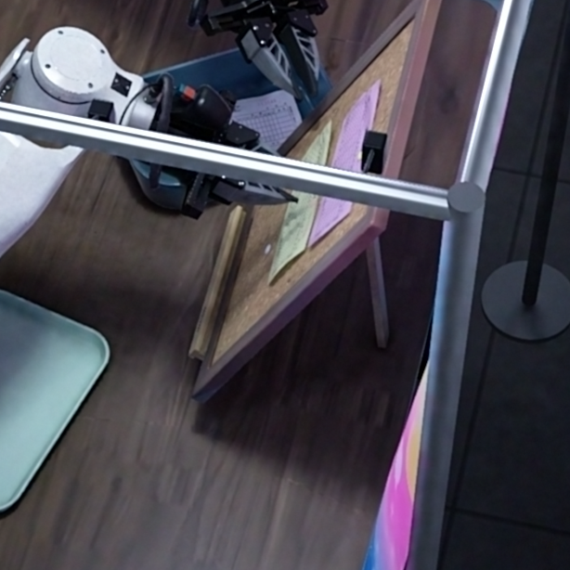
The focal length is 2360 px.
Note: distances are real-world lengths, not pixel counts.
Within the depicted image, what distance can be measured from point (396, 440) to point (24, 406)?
1.294ft

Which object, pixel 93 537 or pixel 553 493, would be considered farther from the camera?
pixel 553 493

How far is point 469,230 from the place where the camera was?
4.477 feet

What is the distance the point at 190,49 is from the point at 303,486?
0.60 meters

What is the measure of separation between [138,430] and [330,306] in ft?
0.84

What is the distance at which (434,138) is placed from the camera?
2.71m

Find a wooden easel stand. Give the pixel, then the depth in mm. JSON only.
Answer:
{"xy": [225, 255], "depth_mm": 2533}

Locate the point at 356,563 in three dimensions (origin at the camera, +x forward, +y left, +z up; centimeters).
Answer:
(239.8, -7.2, -28.2)

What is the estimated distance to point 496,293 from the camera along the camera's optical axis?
11.403 feet

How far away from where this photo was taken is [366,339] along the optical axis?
2550 millimetres

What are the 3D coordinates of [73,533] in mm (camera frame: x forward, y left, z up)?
(2414, 215, -253)

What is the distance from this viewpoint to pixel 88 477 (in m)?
2.45

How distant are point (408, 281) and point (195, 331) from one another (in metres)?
0.26

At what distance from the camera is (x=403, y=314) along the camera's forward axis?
2568 mm

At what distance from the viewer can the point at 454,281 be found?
1.41 meters

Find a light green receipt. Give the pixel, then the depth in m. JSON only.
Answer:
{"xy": [291, 239], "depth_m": 2.344}

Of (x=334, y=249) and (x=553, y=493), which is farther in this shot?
(x=553, y=493)

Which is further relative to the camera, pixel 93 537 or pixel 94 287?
pixel 94 287

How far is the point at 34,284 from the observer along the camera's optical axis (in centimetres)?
258.6
